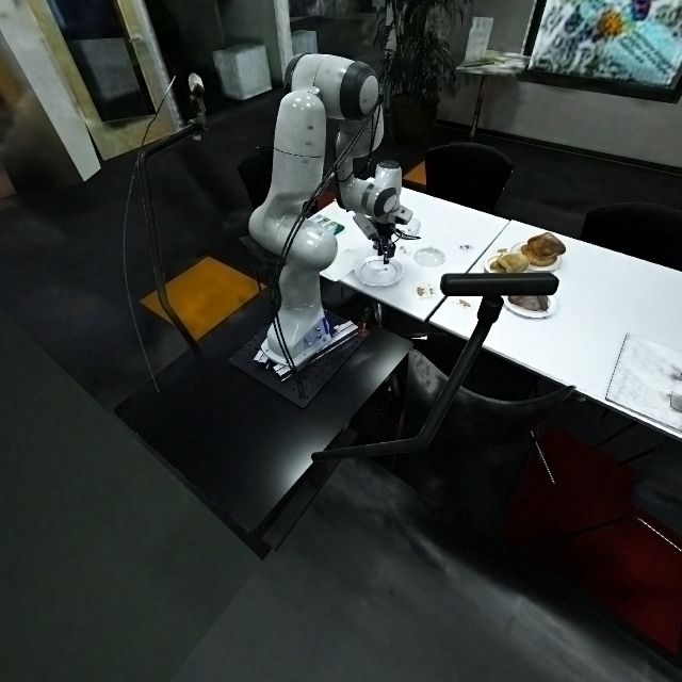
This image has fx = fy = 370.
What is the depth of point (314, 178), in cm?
80.8
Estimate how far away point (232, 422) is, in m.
1.027
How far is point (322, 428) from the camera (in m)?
1.005
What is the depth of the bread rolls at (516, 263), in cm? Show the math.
Physical size ≈ 10.7 cm
Opposite edges: (500, 263), (529, 263)
Apparent size = 529 - 500 = 29 px
Distance = focal length · physical size / apparent size = 370 · 10.7 / 29 = 136.5 cm
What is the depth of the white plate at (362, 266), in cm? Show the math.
Physical size ≈ 19.2 cm
Opposite edges: (353, 271), (403, 271)
Apparent size = 403 - 353 = 50 px
Distance = focal length · physical size / apparent size = 370 · 19.2 / 50 = 142.1 cm
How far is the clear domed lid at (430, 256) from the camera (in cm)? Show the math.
Physical size ≈ 12.4 cm
Opposite edges: (413, 256), (445, 256)
Apparent size = 445 - 413 = 32 px
Distance = focal length · physical size / apparent size = 370 · 12.4 / 32 = 143.4 cm
